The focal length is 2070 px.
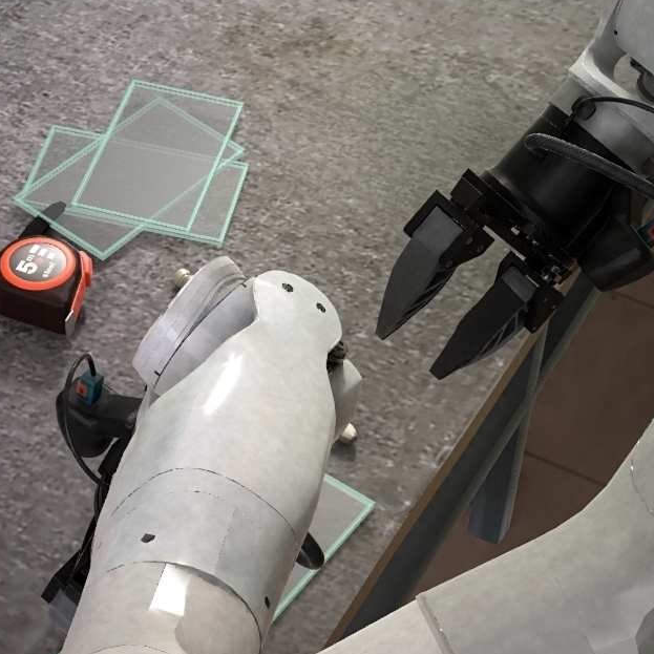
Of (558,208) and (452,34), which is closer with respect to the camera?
(558,208)

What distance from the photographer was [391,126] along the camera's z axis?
1.570 m

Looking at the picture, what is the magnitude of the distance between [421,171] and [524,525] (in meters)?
0.851

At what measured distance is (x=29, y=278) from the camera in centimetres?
138.1

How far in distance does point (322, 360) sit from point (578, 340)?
60.78 inches

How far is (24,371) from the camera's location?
4.509 feet

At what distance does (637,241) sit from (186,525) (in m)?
0.418

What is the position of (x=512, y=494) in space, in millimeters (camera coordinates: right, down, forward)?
(202, 182, 2243)

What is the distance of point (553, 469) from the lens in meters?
2.362

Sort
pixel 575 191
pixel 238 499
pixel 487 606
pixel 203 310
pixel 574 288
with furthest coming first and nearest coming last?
1. pixel 574 288
2. pixel 575 191
3. pixel 203 310
4. pixel 238 499
5. pixel 487 606

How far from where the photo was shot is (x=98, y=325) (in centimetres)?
140.7

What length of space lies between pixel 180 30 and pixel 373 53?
0.154 meters

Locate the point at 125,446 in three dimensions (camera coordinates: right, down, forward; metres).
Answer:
(-0.110, 0.065, 1.130)

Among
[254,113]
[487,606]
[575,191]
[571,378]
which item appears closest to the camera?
[487,606]

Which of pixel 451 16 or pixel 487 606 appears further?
pixel 451 16

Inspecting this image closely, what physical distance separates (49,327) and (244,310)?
0.394 metres

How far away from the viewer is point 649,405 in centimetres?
244.0

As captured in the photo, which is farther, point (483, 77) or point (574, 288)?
point (574, 288)

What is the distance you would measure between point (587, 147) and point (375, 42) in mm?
460

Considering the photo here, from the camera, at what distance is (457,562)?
2.262 metres

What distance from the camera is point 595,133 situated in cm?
120.7

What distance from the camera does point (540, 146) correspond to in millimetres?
1178

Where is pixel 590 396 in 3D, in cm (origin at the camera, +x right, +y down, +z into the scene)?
(31.2, 8.2, 244.5)
